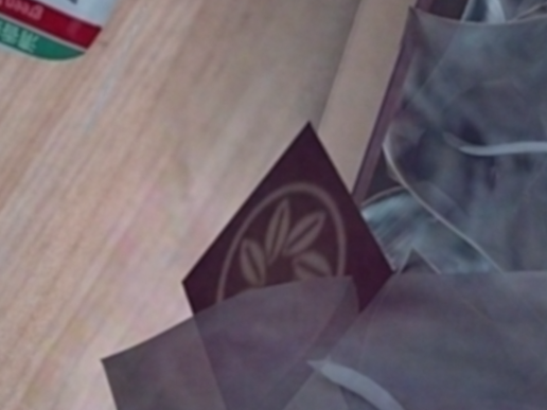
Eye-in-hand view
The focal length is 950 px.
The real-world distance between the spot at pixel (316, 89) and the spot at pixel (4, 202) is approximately 7 centimeters.
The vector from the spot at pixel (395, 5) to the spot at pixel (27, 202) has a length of 10 centimeters.
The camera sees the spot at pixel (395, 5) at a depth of 15 centimeters.
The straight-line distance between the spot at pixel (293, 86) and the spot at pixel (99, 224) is 5 centimeters.
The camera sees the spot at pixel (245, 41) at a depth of 20 centimeters.
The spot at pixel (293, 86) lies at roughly 20 centimeters from the camera.
